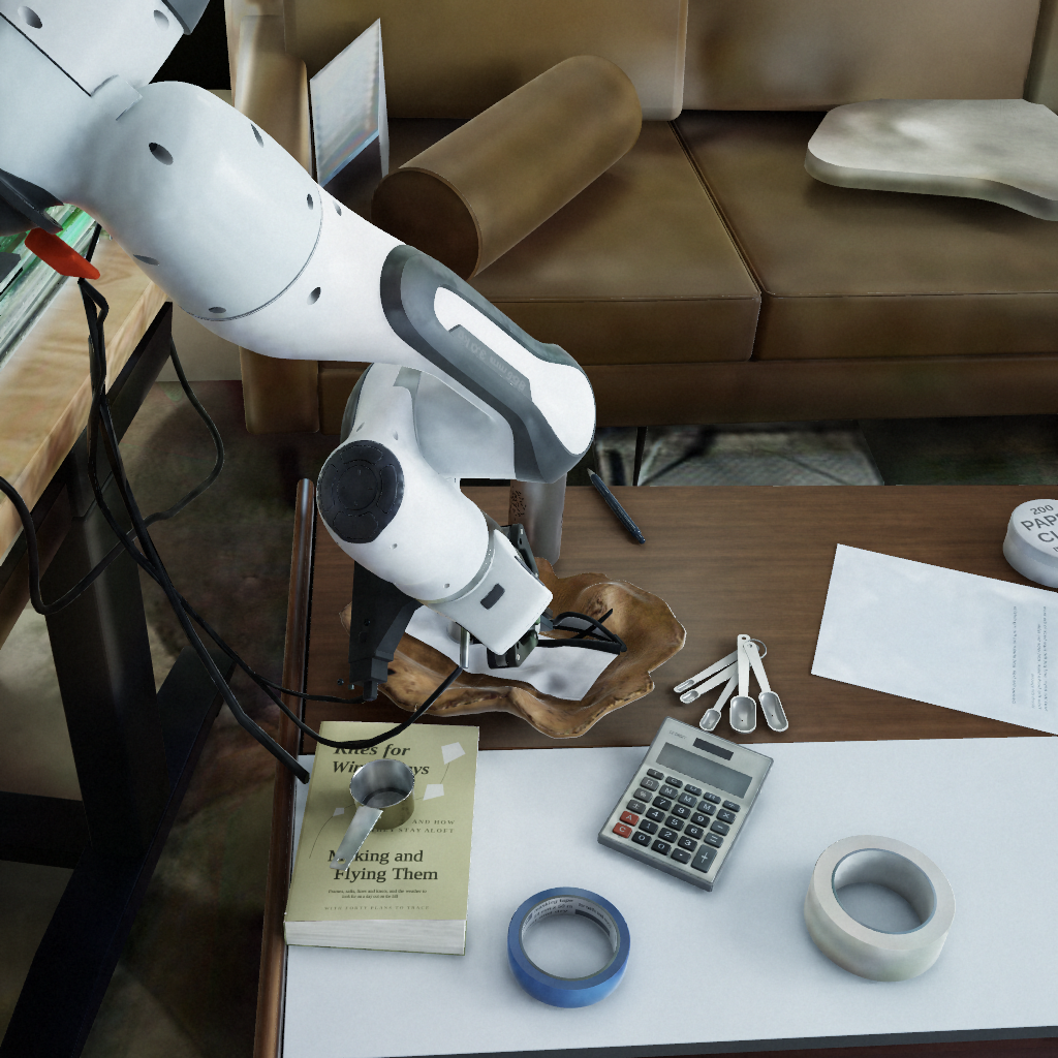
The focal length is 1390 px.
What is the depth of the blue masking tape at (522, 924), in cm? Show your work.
True size: about 9.4 cm
Edges: (507, 938), (629, 956)
Size in pixels = sqrt((629 - 507)^2 + (956 - 938)^2) = 123 px
Depth = focal length * true size / size in pixels = 1390 * 9.4 / 123 = 106.2 cm
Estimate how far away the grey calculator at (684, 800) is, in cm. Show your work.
True size: about 10.5 cm
Edges: (632, 777), (744, 827)
Size in pixels = sqrt((744 - 632)^2 + (827 - 777)^2) = 123 px
Depth = focal length * true size / size in pixels = 1390 * 10.5 / 123 = 118.7 cm
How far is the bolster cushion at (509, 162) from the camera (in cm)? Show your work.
True size: about 17.0 cm
Edges: (474, 117), (551, 215)
Size in pixels = sqrt((551 - 474)^2 + (215 - 117)^2) = 125 px
Depth = focal length * true size / size in pixels = 1390 * 17.0 / 125 = 189.0 cm
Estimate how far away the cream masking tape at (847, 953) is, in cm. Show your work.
True size: about 10.9 cm
Edges: (809, 885), (948, 931)
Size in pixels = sqrt((948 - 809)^2 + (931 - 885)^2) = 146 px
Depth = focal length * true size / size in pixels = 1390 * 10.9 / 146 = 103.8 cm
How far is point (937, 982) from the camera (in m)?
1.083
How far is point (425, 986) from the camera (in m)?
1.055
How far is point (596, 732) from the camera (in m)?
1.272
